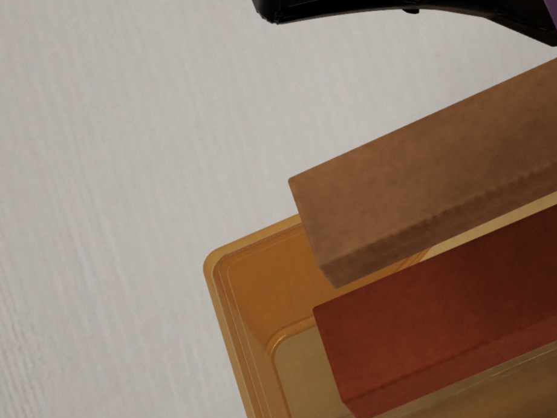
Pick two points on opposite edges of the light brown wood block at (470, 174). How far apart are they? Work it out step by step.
Real size ≈ 3.2 cm
Endpoints: (442, 109), (491, 220)
Size in pixels = √((491 − 442)² + (220 − 109)²) = 121 px
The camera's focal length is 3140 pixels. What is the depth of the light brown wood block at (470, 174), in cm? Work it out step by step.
Depth = focal length × real size ÷ size in pixels = 3140 × 3.2 ÷ 121 = 83.0 cm
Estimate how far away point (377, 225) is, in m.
0.803
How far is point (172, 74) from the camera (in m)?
0.949
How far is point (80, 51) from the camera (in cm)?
96.4
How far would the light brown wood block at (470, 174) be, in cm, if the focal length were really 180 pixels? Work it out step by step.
Depth = focal length × real size ÷ size in pixels = 180 × 3.2 ÷ 121 = 4.8 cm
